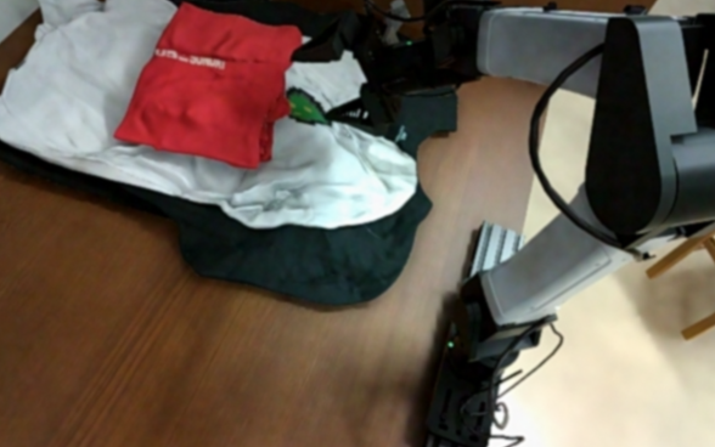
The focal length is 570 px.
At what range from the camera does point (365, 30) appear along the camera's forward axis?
0.62 m

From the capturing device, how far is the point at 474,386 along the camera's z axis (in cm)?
63.6

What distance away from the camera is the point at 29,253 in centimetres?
66.5

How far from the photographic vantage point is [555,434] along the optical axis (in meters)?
1.40

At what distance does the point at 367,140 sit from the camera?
77.5cm

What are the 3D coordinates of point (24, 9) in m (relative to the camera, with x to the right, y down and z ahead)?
(-0.491, -0.317, 0.845)

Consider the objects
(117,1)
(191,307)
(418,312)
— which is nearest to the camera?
(191,307)

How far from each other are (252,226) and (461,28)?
32.5 cm

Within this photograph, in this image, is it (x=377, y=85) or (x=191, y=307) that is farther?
(x=191, y=307)

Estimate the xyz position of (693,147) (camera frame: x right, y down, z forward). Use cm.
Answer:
(18.8, -4.2, 31.5)

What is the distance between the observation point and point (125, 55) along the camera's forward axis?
788 mm

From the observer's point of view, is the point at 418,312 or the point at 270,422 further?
the point at 418,312

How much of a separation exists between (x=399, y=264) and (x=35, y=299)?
0.42 meters

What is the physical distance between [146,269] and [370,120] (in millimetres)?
321

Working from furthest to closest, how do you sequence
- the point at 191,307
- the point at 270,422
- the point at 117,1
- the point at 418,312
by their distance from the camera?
the point at 117,1
the point at 418,312
the point at 191,307
the point at 270,422

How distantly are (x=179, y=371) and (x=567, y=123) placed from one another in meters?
1.74

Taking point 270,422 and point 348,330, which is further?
point 348,330

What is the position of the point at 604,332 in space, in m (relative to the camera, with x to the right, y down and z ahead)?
(0.696, 0.306, 1.579)

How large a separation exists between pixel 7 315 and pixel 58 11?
469mm

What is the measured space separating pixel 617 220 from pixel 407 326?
388mm

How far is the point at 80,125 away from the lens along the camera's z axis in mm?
724

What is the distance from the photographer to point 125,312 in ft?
2.12

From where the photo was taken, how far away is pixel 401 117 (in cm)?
82.7
